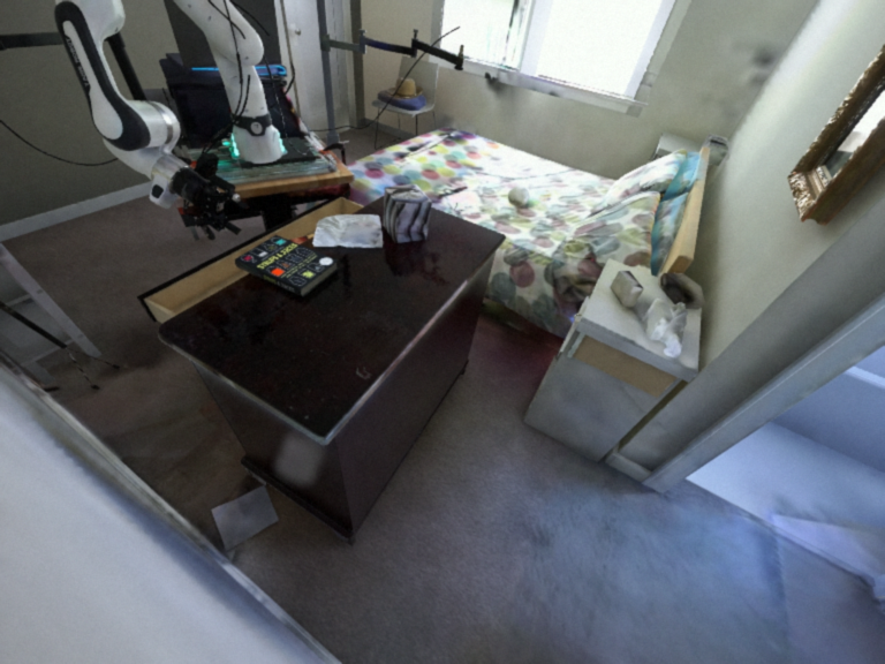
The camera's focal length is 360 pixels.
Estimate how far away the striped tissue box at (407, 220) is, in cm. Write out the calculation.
True span ≈ 17.6 cm
Opposite edges: (407, 184), (407, 241)
Span in the image = 241 - 184 = 57 px
Distance = focal length * true span / span in the image = 360 * 17.6 / 57 = 111.2 cm
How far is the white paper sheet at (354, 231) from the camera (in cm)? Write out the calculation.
True span ≈ 20.4 cm
Opposite edges: (315, 231), (381, 231)
Span in the image = 381 - 315 = 66 px
Distance = focal length * true span / span in the image = 360 * 20.4 / 66 = 111.3 cm
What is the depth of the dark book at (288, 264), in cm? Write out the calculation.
True span ≈ 22.0 cm
Opposite edges: (251, 249), (324, 280)
Span in the image = sqrt((324 - 251)^2 + (280 - 249)^2) = 79 px
Distance = focal length * true span / span in the image = 360 * 22.0 / 79 = 100.3 cm
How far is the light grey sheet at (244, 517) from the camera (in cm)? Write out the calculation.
True span ≈ 14.4 cm
Opposite edges: (236, 499), (253, 535)
Span in the image = sqrt((253 - 236)^2 + (535 - 499)^2) = 40 px
Distance = focal length * true span / span in the image = 360 * 14.4 / 40 = 129.6 cm
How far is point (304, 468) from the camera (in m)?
0.961
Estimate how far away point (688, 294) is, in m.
1.231
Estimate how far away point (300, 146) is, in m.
1.378
